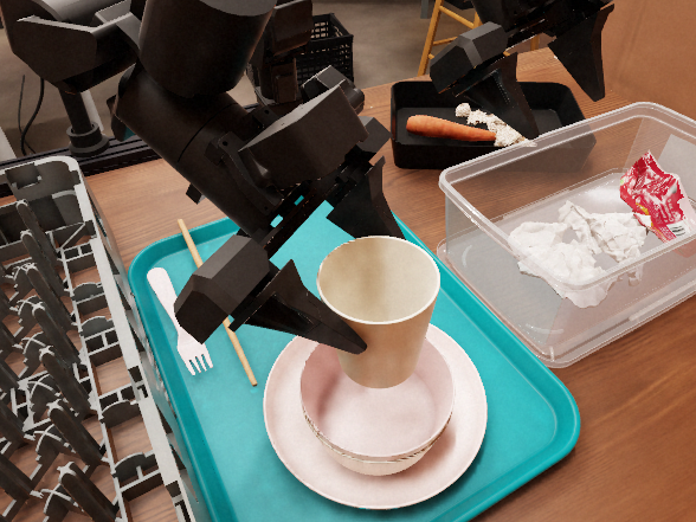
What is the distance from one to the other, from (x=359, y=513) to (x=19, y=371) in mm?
346

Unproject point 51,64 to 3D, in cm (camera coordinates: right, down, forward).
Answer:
(-16.7, -11.1, 29.3)

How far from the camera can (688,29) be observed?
71.8 cm

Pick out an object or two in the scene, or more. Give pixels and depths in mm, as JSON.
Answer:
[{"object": "cream cup", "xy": [400, 282], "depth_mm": 369}, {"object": "bowl", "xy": [353, 462], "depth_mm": 378}, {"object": "white crumpled napkin", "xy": [611, 236], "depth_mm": 539}, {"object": "gray dishwasher rack", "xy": [40, 218], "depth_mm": 611}, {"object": "wooden chopstick", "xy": [231, 333], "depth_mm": 506}, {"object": "red snack wrapper", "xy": [648, 180], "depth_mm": 607}]

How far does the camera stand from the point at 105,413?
0.429 metres

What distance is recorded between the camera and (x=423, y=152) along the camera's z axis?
0.690m

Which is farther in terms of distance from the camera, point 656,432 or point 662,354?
point 662,354

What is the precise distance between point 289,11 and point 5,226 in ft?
1.418

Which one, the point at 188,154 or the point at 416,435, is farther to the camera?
the point at 416,435

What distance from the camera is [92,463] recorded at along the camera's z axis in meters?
0.413

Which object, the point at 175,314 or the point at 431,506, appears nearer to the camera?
the point at 175,314

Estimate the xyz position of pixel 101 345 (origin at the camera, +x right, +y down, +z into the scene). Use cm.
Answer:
(-24.0, 8.2, 50.9)

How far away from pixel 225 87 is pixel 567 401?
0.366 m

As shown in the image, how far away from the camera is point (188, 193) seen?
1.087ft

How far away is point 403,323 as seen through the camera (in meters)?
0.302

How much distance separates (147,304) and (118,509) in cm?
20.3

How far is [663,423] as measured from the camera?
1.471ft

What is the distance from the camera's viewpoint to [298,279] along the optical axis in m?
0.290
